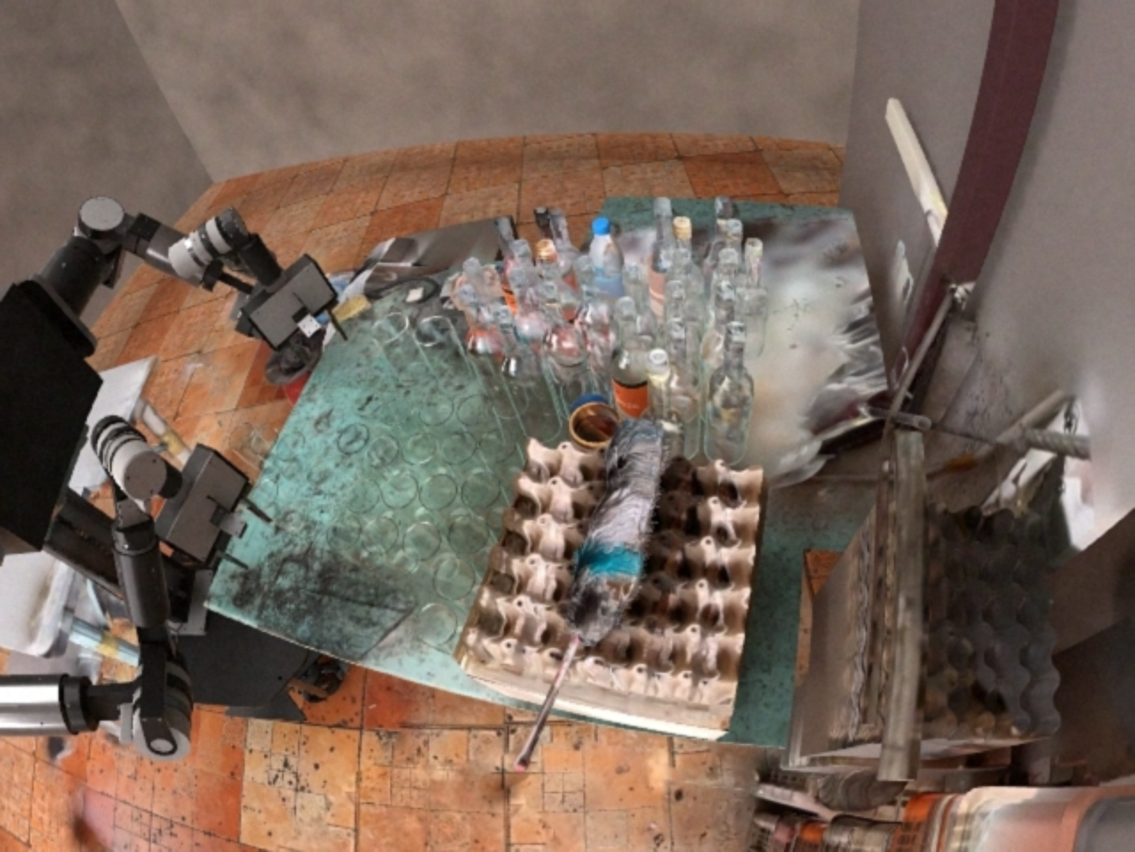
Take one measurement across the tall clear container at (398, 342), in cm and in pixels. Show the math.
Actual span ≈ 14.9 cm
Edge pixels: (382, 317), (424, 381)
Apparent span = √((424 − 382)² + (381 − 317)²) = 77 px
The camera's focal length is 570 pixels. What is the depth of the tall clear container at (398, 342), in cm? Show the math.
Depth = focal length × actual span / apparent span = 570 × 14.9 / 77 = 110.3 cm
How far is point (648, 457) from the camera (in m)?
0.583
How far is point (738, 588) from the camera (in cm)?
53.5
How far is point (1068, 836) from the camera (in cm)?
18.1
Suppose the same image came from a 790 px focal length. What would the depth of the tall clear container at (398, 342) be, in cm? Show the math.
Depth = focal length × actual span / apparent span = 790 × 14.9 / 77 = 152.9 cm
